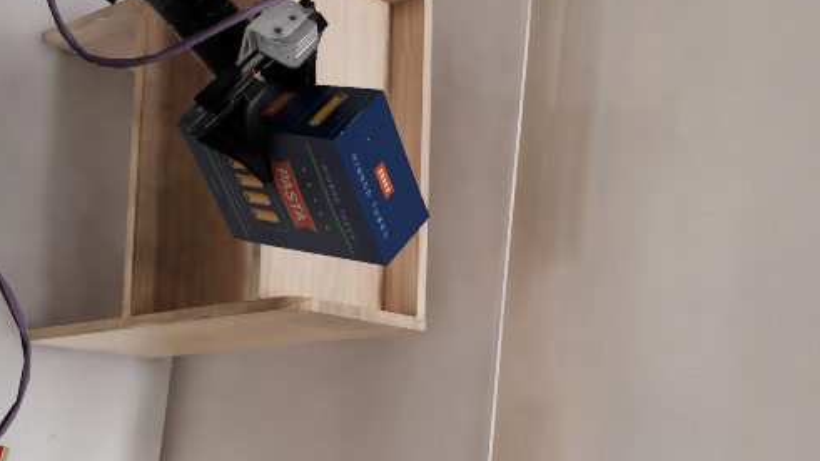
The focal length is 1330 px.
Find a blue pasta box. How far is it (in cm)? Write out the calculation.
Position in the image: (329, 144)
Edge pixels: (270, 82), (336, 257)
Span in the image = sqrt((336 - 270)^2 + (257 - 82)^2) = 187 px
Physical span: about 17.1 cm
Depth = focal length * physical span / span in the image = 1330 * 17.1 / 187 = 121.6 cm
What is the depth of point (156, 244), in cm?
153.1
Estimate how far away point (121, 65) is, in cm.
104.8
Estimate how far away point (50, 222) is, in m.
1.69
